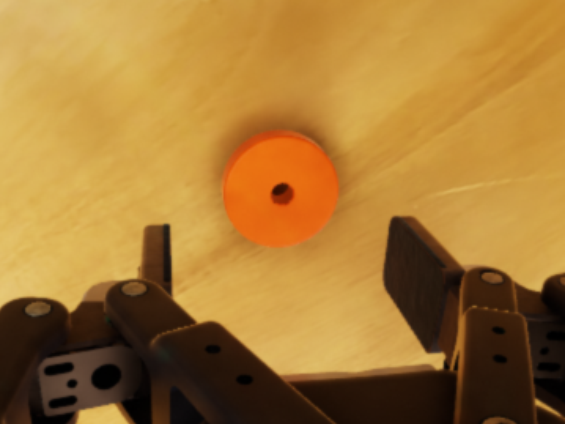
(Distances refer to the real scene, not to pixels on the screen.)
**Please give distance of pixel <354, 202> from pixel <238, 243>.**
In the real scene, pixel <354, 202> and pixel <238, 243> are separated by 4.1 cm, point to point.

**Ranking pixel <354, 202> and pixel <151, 322> by distance from the camera, which comes out farther?**
Checking pixel <354, 202> against pixel <151, 322>, the farther from the camera turns out to be pixel <354, 202>.

**How much farther from the camera is pixel <545, 243> than pixel <147, 213>?**
The depth gap between pixel <147, 213> and the farther pixel <545, 243> is 3.1 cm.

**Pixel <302, 379> and pixel <238, 243>: which one is nearer to the camera?**
Between pixel <302, 379> and pixel <238, 243>, the one closer to the camera is pixel <302, 379>.

**How far back from the lens is pixel <104, 175>?**
The range from the camera to pixel <104, 175> is 19.1 cm.

